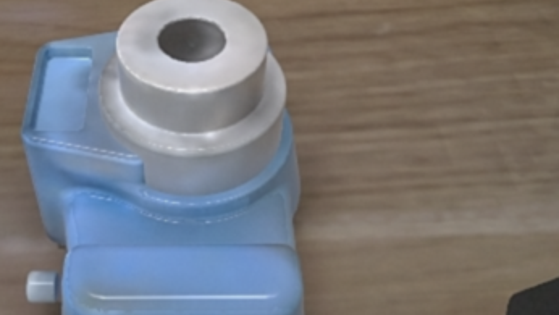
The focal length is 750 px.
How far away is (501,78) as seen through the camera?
20.7cm

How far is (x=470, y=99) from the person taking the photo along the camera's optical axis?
0.658 ft

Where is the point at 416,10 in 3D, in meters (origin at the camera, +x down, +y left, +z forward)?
(-0.043, -0.039, 0.223)

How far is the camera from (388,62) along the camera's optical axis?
0.681 feet

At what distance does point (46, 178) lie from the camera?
14.1 centimetres

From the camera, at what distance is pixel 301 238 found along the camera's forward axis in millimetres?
167

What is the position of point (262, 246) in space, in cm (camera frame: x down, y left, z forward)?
(1.5, 0.3, 12.8)

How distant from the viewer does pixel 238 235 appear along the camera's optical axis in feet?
0.454

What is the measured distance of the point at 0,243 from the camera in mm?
159

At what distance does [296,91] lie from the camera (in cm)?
19.7

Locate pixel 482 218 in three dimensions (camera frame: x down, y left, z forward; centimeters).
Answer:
(1.4, -4.5, 17.5)

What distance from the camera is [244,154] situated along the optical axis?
0.134 meters
